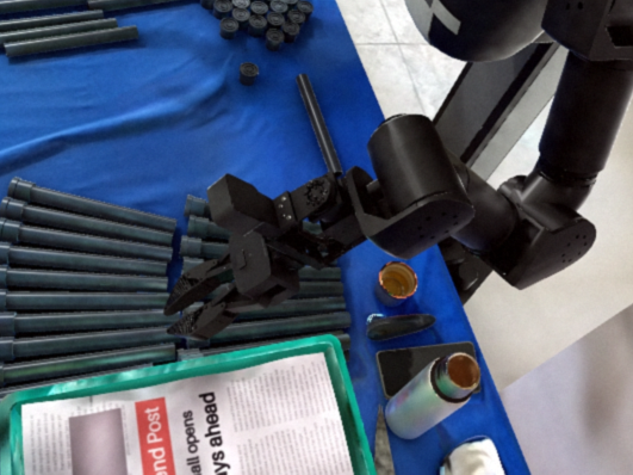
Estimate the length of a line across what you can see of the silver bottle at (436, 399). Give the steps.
True size ≈ 6.5 cm
Endpoints: (415, 376), (450, 414)
Size in pixels = sqrt((450 - 415)^2 + (414 - 376)^2) = 52 px
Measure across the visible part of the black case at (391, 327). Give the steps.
True size ≈ 9.8 cm
Endpoints: (365, 327), (427, 327)
Size in pixels = 427 - 365 = 62 px
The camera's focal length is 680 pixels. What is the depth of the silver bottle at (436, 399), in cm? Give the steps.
Depth = focal length * true size / size in pixels = 680 * 6.5 / 52 = 85.0 cm
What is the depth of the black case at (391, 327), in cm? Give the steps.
Depth = focal length * true size / size in pixels = 680 * 9.8 / 62 = 107.5 cm
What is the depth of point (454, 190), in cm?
64.4
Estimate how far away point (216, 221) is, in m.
0.647
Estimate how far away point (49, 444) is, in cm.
74.5
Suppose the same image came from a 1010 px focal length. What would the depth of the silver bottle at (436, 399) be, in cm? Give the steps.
Depth = focal length * true size / size in pixels = 1010 * 6.5 / 52 = 126.2 cm
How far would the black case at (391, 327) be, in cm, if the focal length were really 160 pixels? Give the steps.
Depth = focal length * true size / size in pixels = 160 * 9.8 / 62 = 25.3 cm
